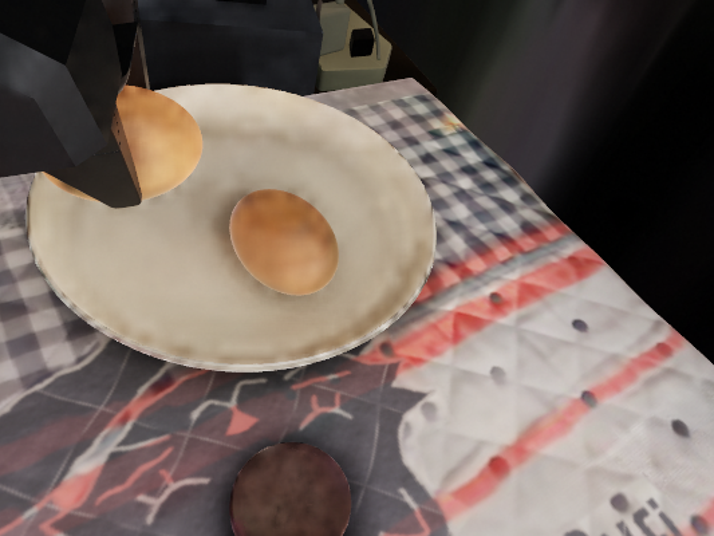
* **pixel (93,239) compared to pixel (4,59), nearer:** Pixel (4,59)
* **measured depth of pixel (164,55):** 457 mm
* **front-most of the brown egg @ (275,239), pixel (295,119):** The brown egg @ (275,239)
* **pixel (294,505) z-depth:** 217 mm
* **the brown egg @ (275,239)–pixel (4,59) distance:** 158 mm
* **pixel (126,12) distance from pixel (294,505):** 190 mm
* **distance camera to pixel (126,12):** 213 mm
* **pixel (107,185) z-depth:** 201 mm
